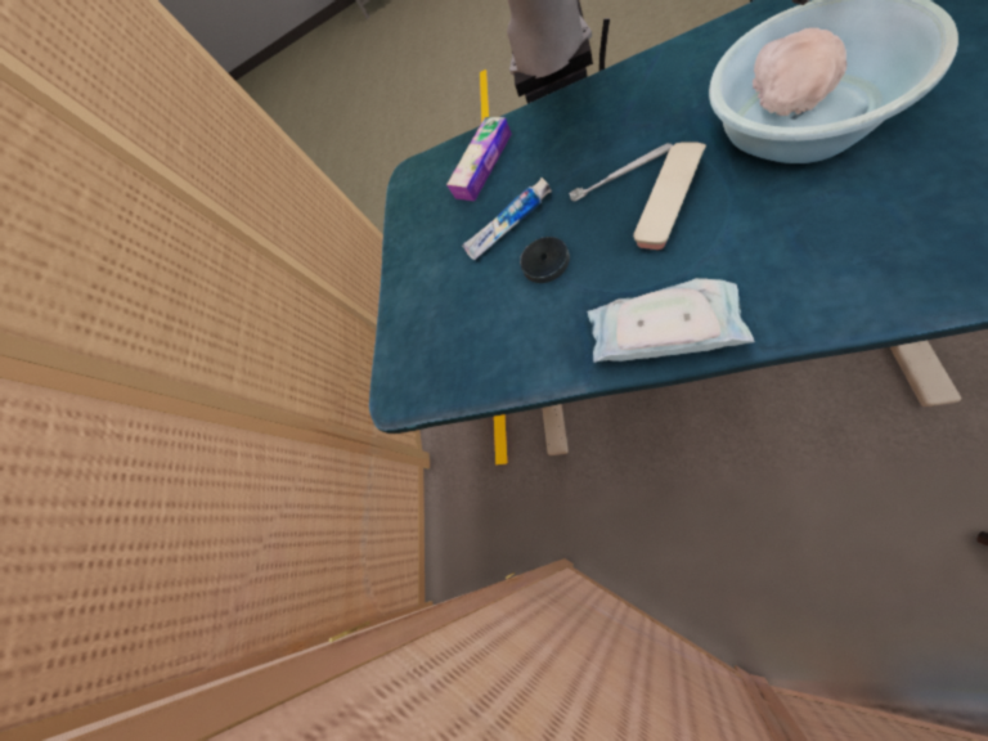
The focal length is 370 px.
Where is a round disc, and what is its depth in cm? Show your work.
Position in the image: (553, 259)
Opposite edges: (522, 271), (567, 249)
Apparent size = √((567 - 522)² + (271 - 249)²) = 50 px
True size ≈ 8.4 cm
Distance = focal length · true size / apparent size = 370 · 8.4 / 50 = 62.2 cm
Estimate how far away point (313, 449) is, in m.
0.958
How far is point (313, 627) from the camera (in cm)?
85.4
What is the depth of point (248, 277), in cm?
95.9
